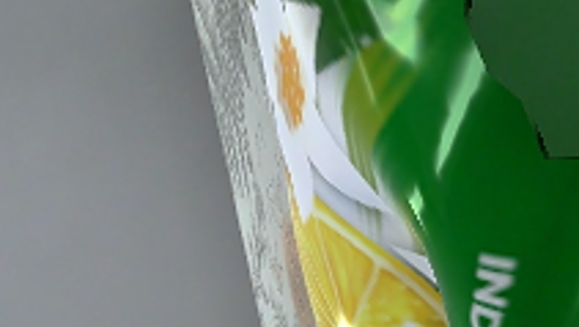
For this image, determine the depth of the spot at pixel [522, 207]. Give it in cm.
I'd estimate 8.1 centimeters.
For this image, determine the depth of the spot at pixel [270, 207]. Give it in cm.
I'd estimate 47.3 centimeters.
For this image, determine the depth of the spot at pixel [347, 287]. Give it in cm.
I'd estimate 11.1 centimeters.
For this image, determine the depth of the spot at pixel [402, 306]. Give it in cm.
I'd estimate 10.6 centimeters.
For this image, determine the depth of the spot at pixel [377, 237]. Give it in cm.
I'd estimate 10.1 centimeters.
